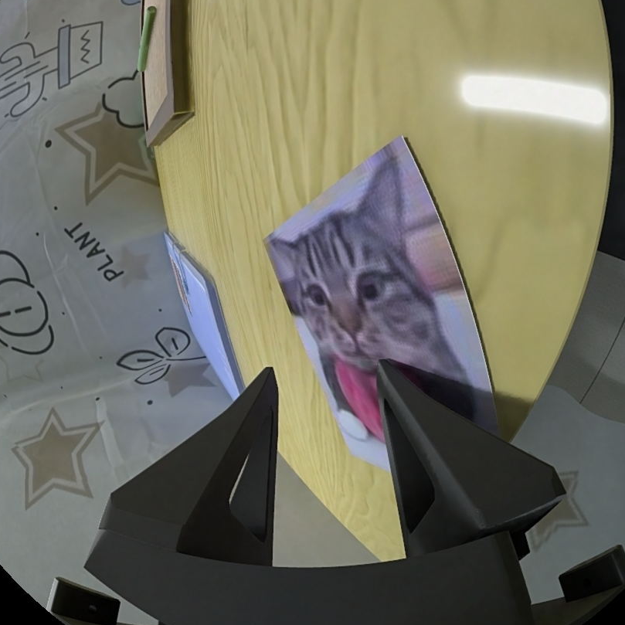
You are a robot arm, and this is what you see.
Of the cork board at (170,25) and pixel (412,402), the more distant from the viewpoint is the cork board at (170,25).
Checking the light blue file folder at (188,266) against pixel (400,349), the farther from the camera turns out to be the light blue file folder at (188,266).
Measured in 3D, the distance from the light blue file folder at (188,266) to the cork board at (170,25) is 28.2 cm.
Of pixel (394,466) and pixel (358,384), the shallower in depth is pixel (394,466).
